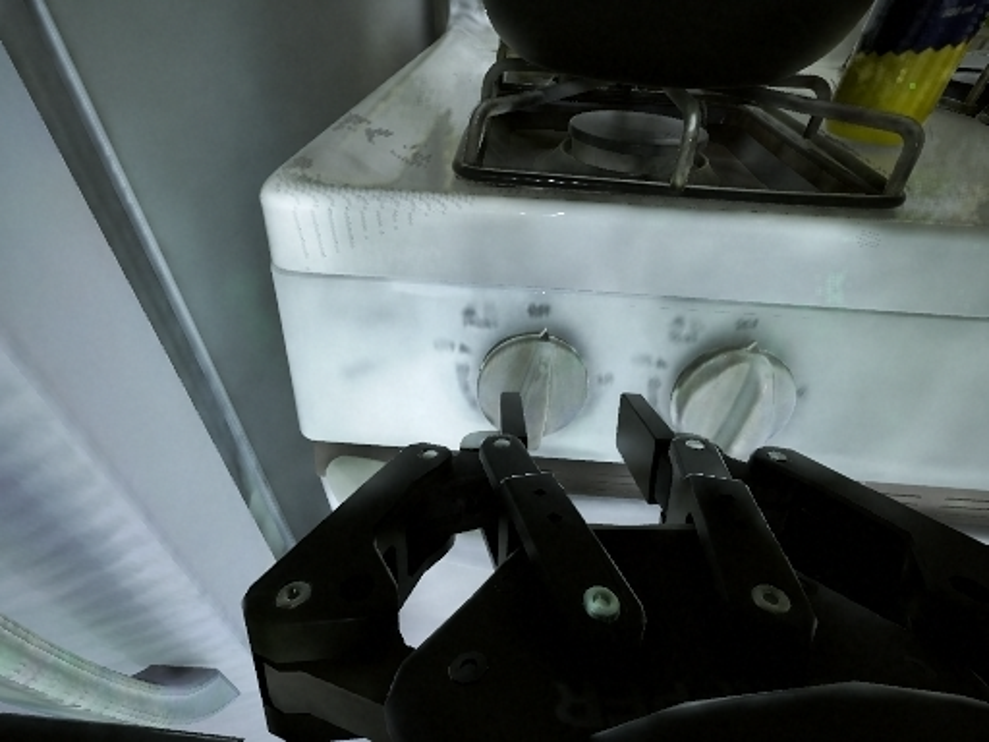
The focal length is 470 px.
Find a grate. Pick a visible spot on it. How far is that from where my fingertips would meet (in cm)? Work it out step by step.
Where the fingertips would meet: at (567, 417), depth ≈ 17.1 cm
Grate: at (460, 165), depth ≈ 22.9 cm
Forward = object depth − fingertip depth = 22.9 − 17.1 = 5.8 cm
Right of the fingertips ≈ -4.3 cm
Down from the fingertips ≈ -11.7 cm
Distance = √(forward² + right² + down²) = √(5.8² + (-4.3)² + (-11.7)²) = 13.7 cm
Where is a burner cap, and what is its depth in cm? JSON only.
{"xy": [634, 128], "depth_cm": 28.9}
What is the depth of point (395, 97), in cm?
30.8
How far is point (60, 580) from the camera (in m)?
0.214
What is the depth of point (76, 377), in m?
0.148
